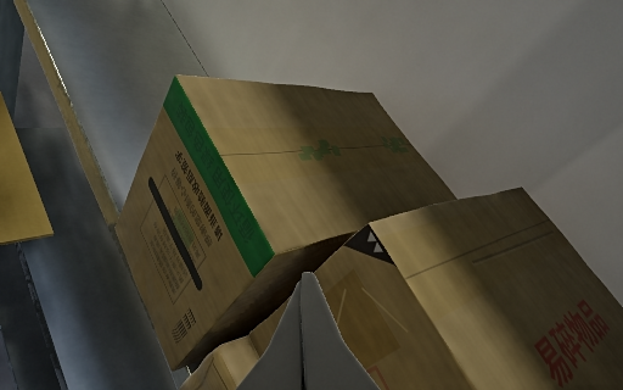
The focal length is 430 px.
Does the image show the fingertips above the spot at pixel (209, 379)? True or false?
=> True.
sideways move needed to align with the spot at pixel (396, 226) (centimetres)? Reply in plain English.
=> With respect to the gripper tips, the lateral displacement of the spot at pixel (396, 226) is 4.4 cm right.
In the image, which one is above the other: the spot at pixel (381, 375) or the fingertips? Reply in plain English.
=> In the image, the fingertips are above the spot at pixel (381, 375).
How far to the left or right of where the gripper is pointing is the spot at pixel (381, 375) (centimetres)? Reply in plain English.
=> Centering the tool tip on the spot at pixel (381, 375) calls for a sideways translation of 3.5 cm right.
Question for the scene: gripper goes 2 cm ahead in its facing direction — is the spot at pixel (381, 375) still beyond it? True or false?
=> True
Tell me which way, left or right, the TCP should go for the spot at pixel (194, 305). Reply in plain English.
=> Aligning the TCP with the spot at pixel (194, 305) requires a shift to the left.
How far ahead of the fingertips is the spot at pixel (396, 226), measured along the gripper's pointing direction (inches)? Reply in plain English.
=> For the fingertips to be even with the spot at pixel (396, 226), the arm must advance 3.4 in.
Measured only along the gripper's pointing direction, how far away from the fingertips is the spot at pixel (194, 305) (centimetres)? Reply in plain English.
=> Ignoring sideways offset, the spot at pixel (194, 305) is ahead of the fingertips along the gripper's axis by 12.3 cm.
